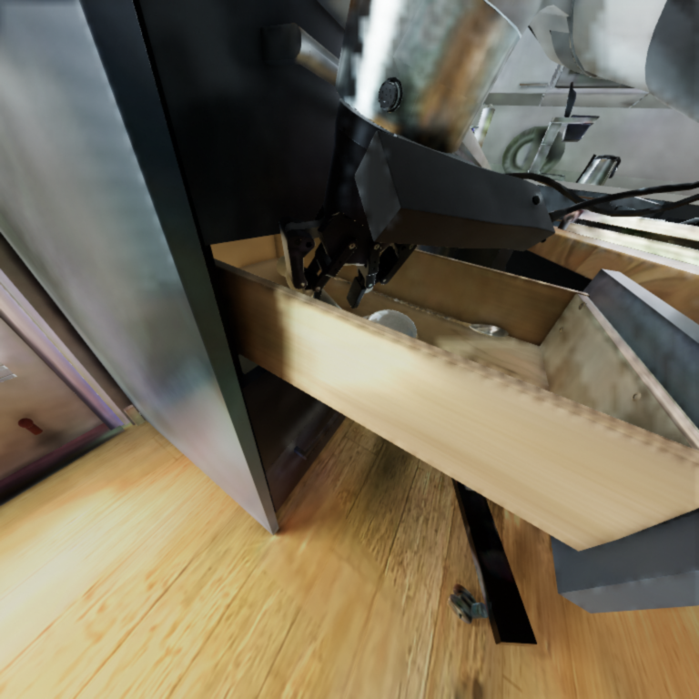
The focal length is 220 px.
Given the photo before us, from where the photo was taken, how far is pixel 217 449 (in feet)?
1.303

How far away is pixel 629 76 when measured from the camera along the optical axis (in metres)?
0.101

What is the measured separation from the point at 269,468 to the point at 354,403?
309 mm

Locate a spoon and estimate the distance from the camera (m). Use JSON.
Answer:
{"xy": [483, 330], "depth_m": 0.341}

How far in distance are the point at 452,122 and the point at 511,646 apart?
0.914 metres

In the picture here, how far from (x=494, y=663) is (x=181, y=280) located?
0.889 meters

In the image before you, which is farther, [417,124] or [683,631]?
[683,631]

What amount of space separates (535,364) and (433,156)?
0.299m

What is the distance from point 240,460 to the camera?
13.69 inches

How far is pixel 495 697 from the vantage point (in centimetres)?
43.8

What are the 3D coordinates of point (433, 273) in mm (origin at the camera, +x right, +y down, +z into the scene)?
(134, -121, 353)

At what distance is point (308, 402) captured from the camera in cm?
44.2

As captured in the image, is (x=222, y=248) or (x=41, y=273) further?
(x=41, y=273)

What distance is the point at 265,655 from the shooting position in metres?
0.445

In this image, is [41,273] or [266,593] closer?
[41,273]

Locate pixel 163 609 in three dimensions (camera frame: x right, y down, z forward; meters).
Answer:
(-0.398, 0.556, 0.475)

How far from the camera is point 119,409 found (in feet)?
2.356

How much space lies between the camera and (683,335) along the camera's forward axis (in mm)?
152
